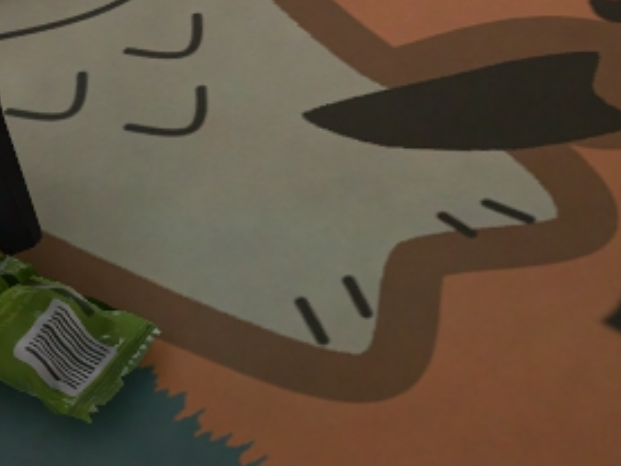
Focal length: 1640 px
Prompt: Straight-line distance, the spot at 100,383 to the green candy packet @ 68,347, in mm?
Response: 11

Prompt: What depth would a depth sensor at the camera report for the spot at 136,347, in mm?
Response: 367

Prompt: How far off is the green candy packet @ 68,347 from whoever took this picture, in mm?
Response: 364

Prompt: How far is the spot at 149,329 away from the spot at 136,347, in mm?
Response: 6

